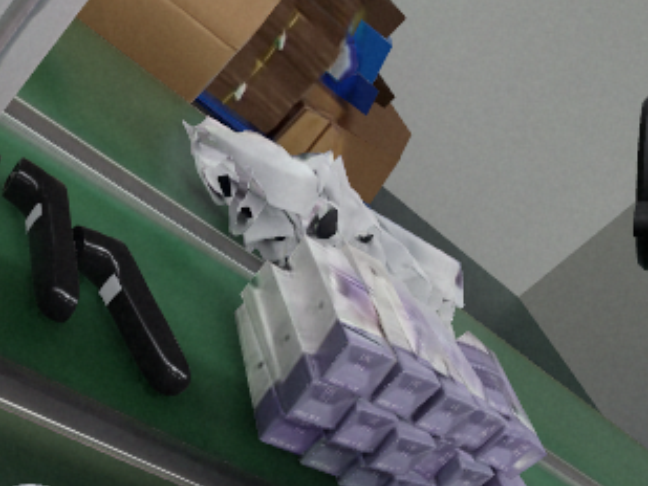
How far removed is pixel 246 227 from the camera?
961 millimetres

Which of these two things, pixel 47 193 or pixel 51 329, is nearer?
pixel 51 329

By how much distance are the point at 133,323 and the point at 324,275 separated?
172mm

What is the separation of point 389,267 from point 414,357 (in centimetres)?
38.9

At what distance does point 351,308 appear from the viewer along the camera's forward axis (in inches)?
26.88

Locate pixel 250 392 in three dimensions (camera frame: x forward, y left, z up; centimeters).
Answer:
(72.5, 6.5, -13.4)

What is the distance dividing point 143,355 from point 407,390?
0.221 m

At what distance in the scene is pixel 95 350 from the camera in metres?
0.603

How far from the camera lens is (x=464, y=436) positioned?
2.441 ft

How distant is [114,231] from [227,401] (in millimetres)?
196

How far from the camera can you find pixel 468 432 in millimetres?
741

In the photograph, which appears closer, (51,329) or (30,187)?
(51,329)

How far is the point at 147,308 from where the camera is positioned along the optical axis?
0.630 meters

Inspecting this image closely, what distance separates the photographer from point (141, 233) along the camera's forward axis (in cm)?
80.0

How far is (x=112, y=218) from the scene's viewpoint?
776 millimetres

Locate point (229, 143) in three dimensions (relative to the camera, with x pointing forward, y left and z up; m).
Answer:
(0.954, 0.109, 0.114)

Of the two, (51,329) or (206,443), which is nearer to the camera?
(51,329)
